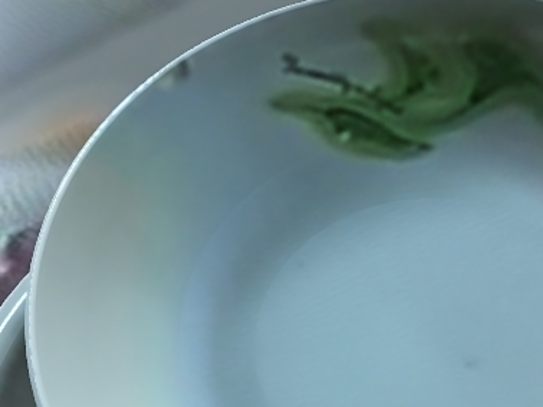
Determine whether the spot at pixel 455,115 is positioned farther from the camera than the spot at pixel 59,363.
=> yes
Let me know the depth of the white plate at 415,386.
=> 346 mm
Could you estimate how far the spot at pixel 414,248 is from the camera?
=> 368 mm
I'm wondering how far the spot at pixel 59,363 is from the white plate at 415,386.
=> 73 mm
Depth of the spot at pixel 327,76 from the viewer?
=> 380 mm
How far does the spot at pixel 527,266 lie from the point of view of this shot?
=> 363 mm
Is the spot at pixel 460,43 at less than 300 mm from the camera?
=> no
The spot at pixel 228,232 — depth?
=> 366 mm
